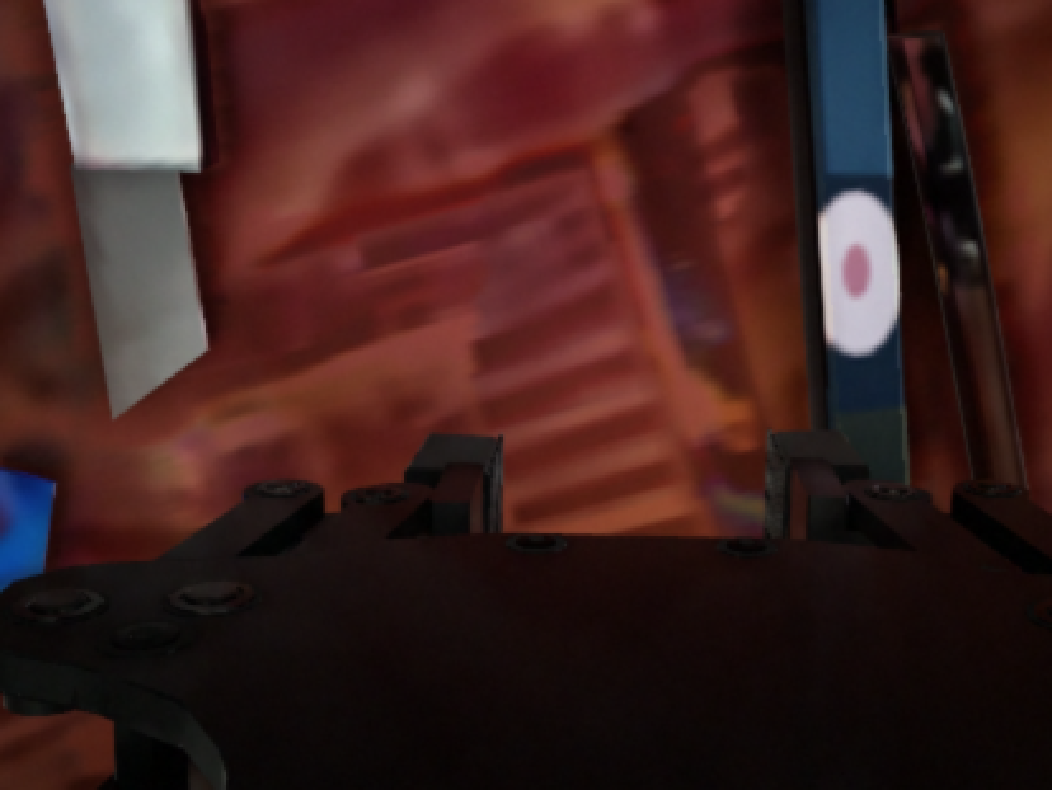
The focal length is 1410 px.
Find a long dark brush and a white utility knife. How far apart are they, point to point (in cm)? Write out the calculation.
Long dark brush: pixel (944, 158), depth ≈ 19.9 cm
White utility knife: pixel (113, 77), depth ≈ 20.1 cm
Difference across the image ≈ 11.8 cm
Depth difference = 20.1 − 19.9 = 0.2 cm
Distance = √(difference across the image² + depth difference²) = √(11.8² + 0.2²) = 11.8 cm
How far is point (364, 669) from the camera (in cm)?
8.6
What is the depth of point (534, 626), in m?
0.094
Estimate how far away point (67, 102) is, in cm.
20.1
